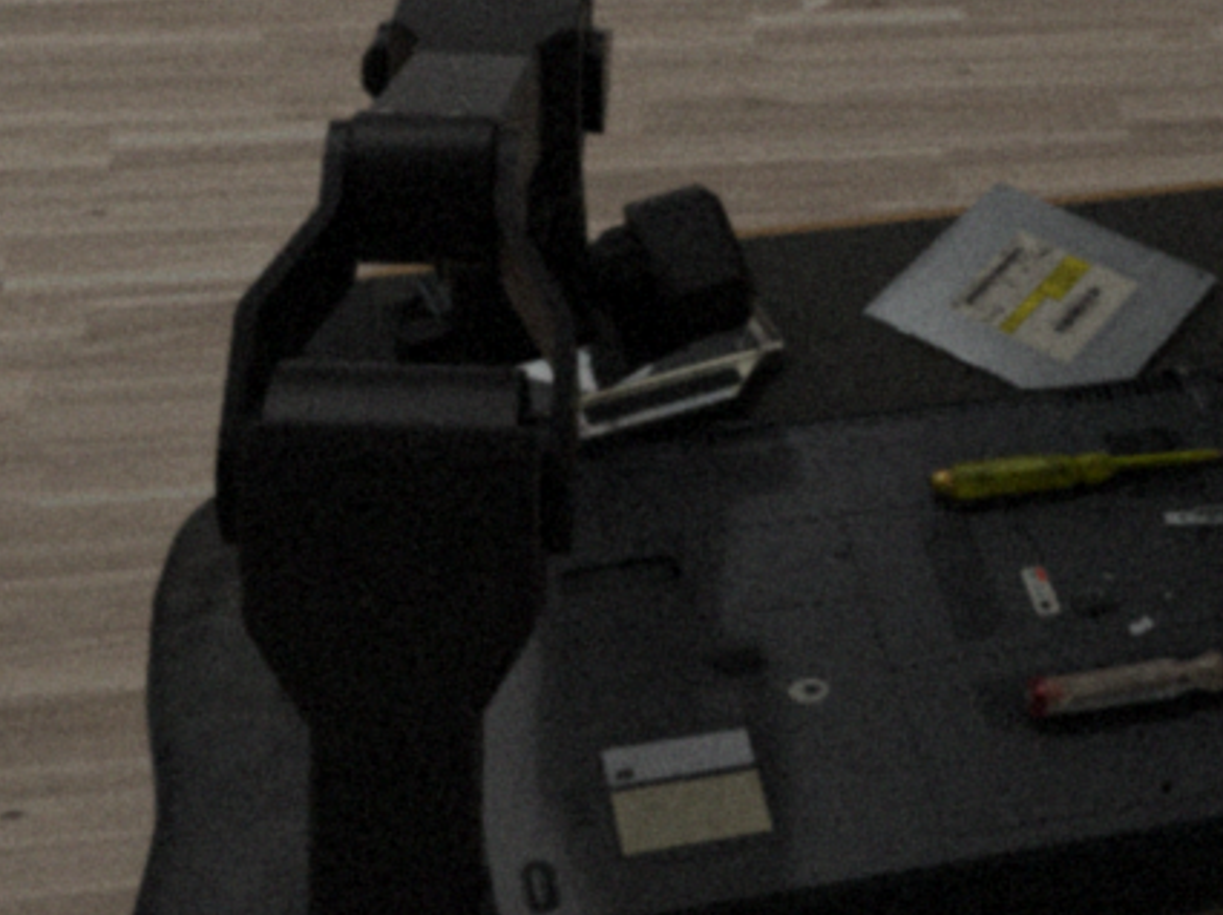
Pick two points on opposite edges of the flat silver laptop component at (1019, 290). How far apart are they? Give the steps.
True size ≈ 12.9 cm
Edge pixels: (927, 250), (1156, 351)
Size in the image = √((1156 - 927)² + (351 - 250)²) = 250 px
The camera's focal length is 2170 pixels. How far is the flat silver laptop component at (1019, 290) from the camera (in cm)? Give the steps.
Depth = focal length × true size / size in the image = 2170 × 12.9 / 250 = 112.0 cm
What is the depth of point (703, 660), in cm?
85.6
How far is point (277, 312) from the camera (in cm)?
54.2
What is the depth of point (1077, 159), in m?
1.659
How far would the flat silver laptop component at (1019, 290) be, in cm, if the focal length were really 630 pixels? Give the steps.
Depth = focal length × true size / size in the image = 630 × 12.9 / 250 = 32.5 cm
